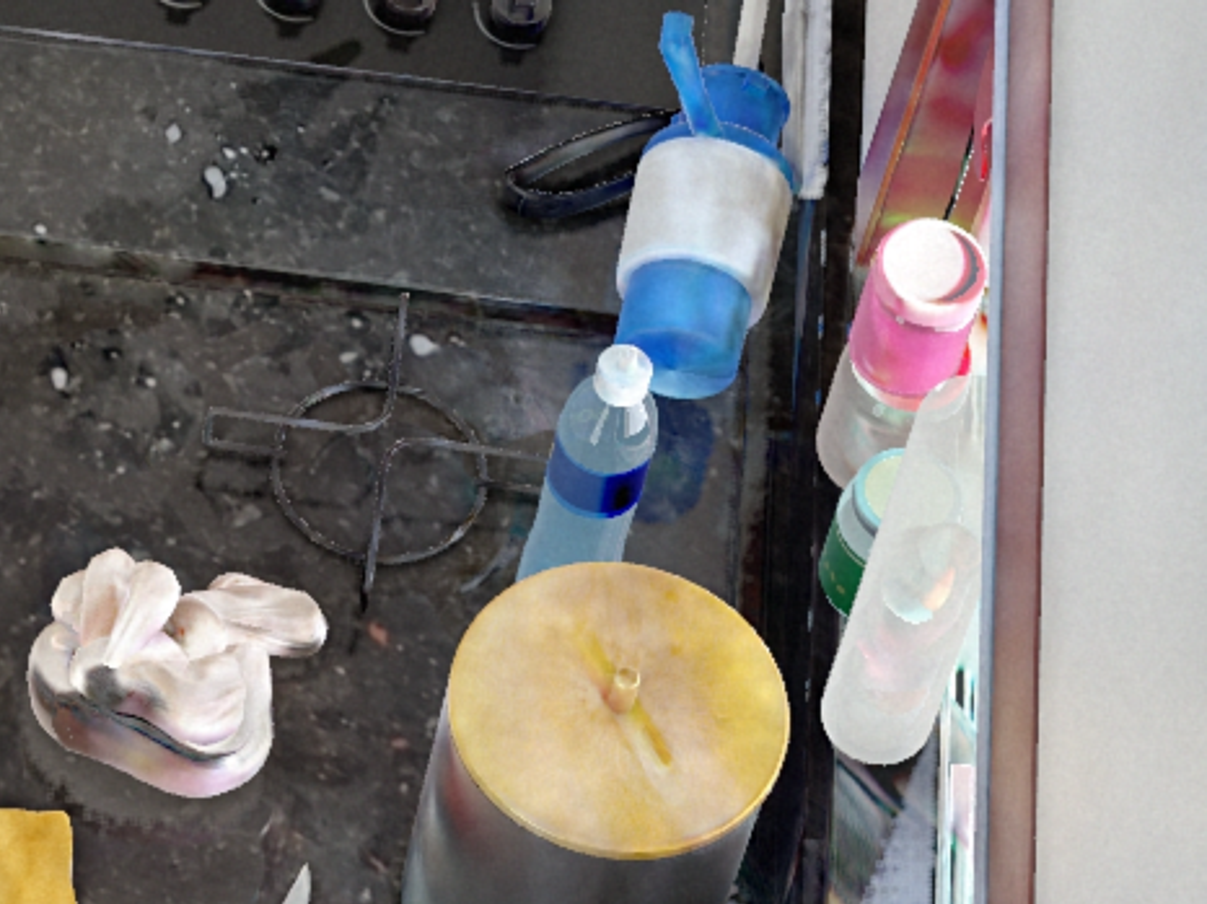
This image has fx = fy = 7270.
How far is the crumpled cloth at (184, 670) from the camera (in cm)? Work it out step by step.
Actual size ≈ 13.8 cm
Edge pixels: (54, 616), (271, 707)
Size in pixels = √((271 − 54)² + (707 − 616)²) = 235 px
Distance = focal length × actual size ÷ size in pixels = 7270 × 13.8 ÷ 235 = 426.9 cm
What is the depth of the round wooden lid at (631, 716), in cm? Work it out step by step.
Actual size ≈ 19.2 cm
Edge pixels: (466, 634), (771, 787)
Size in pixels = √((771 − 466)² + (787 − 634)²) = 341 px
Distance = focal length × actual size ÷ size in pixels = 7270 × 19.2 ÷ 341 = 409.3 cm
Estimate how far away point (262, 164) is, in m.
4.48
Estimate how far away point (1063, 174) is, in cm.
365.2
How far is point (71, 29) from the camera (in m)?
4.51
